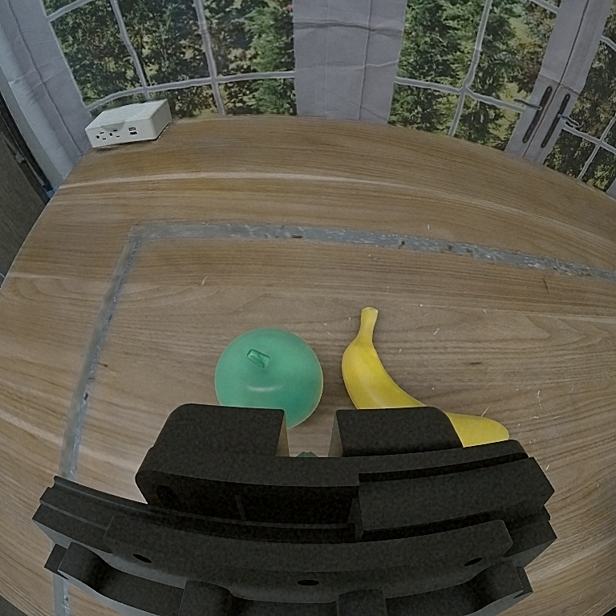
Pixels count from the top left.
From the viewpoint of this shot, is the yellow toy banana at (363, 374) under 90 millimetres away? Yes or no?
No
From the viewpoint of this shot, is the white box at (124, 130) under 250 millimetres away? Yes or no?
No
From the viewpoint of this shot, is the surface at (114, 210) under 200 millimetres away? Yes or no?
No
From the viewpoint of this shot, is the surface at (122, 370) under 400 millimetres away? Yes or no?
Yes
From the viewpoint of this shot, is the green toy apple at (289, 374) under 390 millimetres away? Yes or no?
Yes
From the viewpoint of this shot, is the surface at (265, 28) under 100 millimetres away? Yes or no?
No
